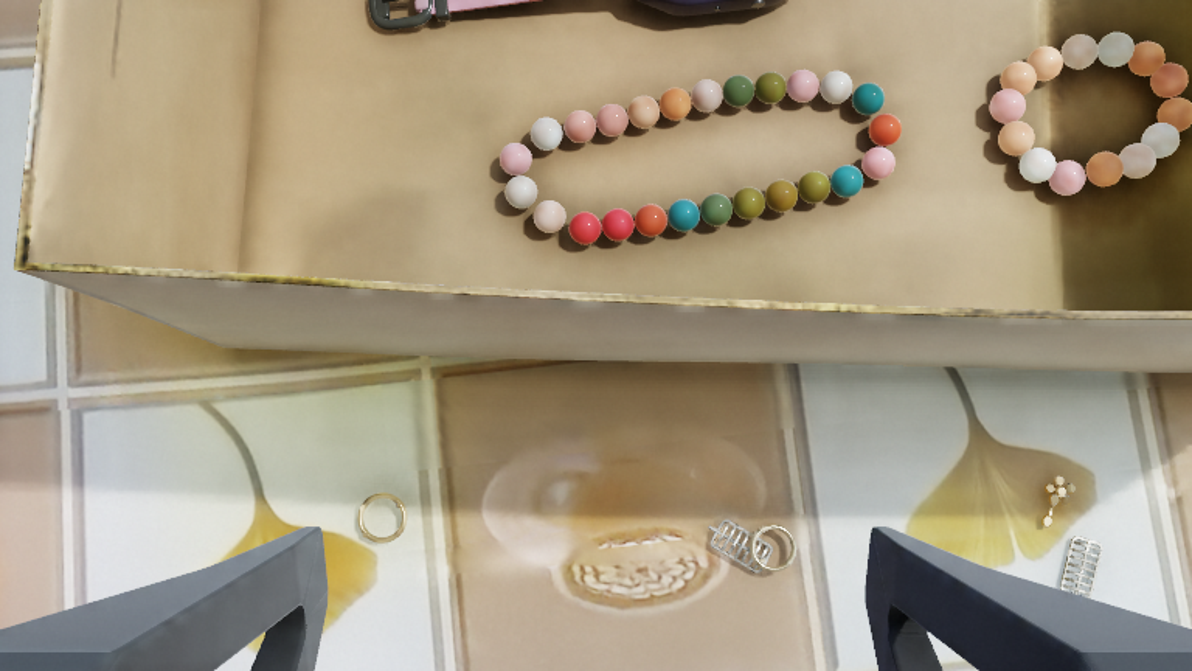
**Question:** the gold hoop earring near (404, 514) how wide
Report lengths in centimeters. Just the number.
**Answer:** 1.4

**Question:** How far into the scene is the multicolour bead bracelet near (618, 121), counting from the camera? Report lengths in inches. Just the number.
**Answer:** 13.2

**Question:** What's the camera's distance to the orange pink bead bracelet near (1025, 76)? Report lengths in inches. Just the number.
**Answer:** 13.2

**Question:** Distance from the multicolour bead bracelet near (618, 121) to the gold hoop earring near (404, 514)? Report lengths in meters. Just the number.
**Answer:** 0.127

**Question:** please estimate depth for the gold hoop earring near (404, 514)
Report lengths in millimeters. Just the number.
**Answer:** 327

